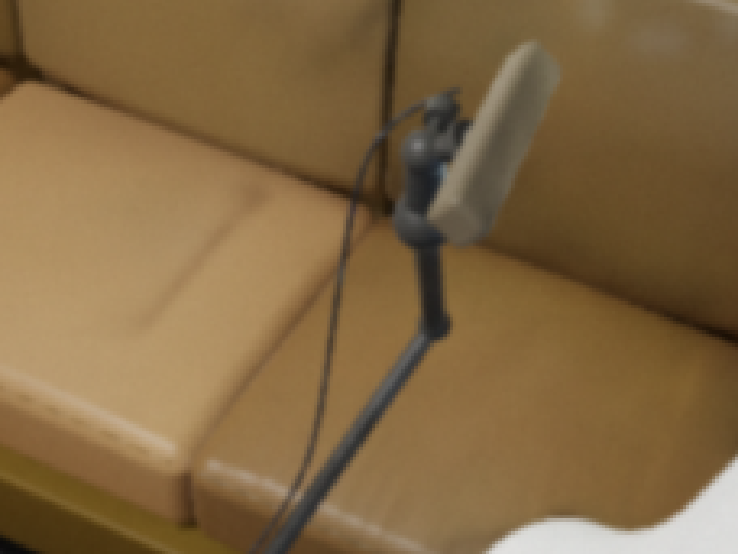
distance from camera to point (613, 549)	2.4 feet
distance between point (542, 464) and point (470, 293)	0.9 feet
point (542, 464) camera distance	5.7 feet
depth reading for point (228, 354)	6.1 feet
